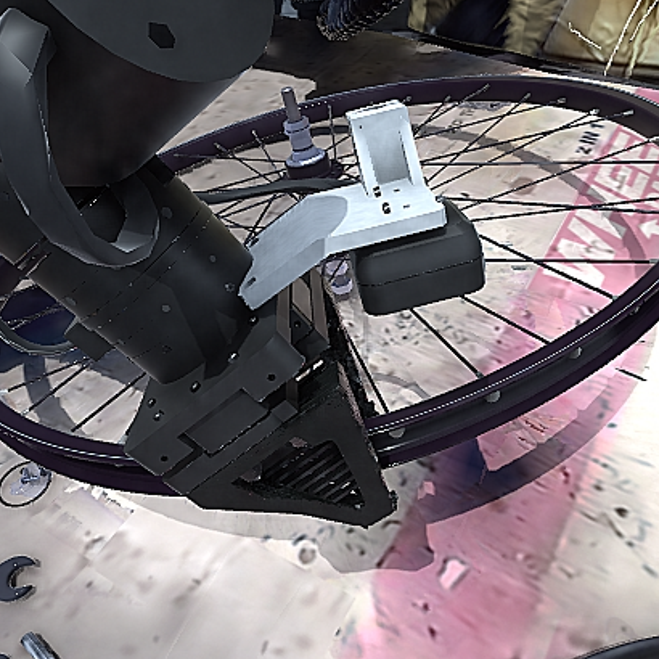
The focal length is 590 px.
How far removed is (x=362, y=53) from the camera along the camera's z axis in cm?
89.3

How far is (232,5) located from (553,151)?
25.33 inches

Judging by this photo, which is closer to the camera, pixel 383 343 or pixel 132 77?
pixel 132 77

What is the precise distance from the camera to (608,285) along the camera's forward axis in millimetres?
536

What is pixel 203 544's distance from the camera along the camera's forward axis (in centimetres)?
40.3

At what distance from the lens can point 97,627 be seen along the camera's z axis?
37.2 cm

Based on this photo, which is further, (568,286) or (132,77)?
(568,286)

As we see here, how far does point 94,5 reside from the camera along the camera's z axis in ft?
0.360

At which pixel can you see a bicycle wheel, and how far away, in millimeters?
[616,335], 293 millimeters

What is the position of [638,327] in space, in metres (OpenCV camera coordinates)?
(0.162, -0.001, 0.298)

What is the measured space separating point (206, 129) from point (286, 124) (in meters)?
0.353

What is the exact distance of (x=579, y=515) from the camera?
388mm

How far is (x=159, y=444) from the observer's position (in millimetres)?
186

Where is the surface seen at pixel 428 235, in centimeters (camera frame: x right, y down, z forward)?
(3.1, -2.9, 18.4)

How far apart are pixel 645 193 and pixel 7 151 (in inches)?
25.90

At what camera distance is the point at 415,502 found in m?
0.408

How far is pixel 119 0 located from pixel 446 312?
44.3 cm

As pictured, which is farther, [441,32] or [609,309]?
[441,32]
